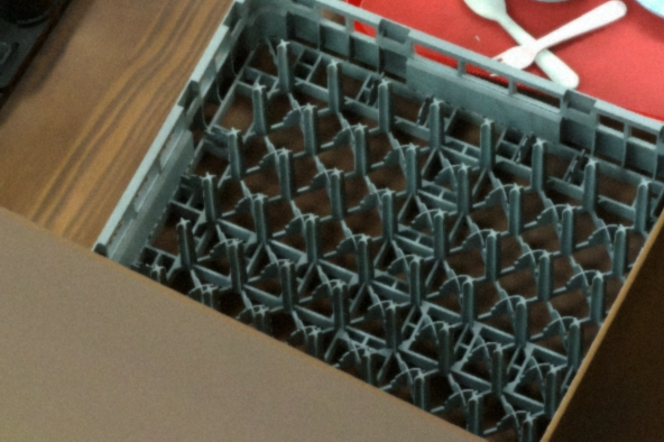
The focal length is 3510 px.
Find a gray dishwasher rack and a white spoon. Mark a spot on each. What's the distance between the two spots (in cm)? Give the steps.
Gray dishwasher rack: at (522, 120), depth ≈ 330.2 cm
White spoon: at (482, 6), depth ≈ 340.4 cm
Offset in the image plane ≈ 11.7 cm
Depth offset = 340.4 − 330.2 = 10.2 cm
Straight-line distance = √(offset in the image plane² + depth offset²) = √(11.7² + 10.2²) = 15.5 cm
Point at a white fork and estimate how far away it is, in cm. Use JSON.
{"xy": [525, 54], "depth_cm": 337.0}
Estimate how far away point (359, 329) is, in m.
3.23
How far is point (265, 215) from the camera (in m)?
3.22
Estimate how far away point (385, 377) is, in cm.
320.7
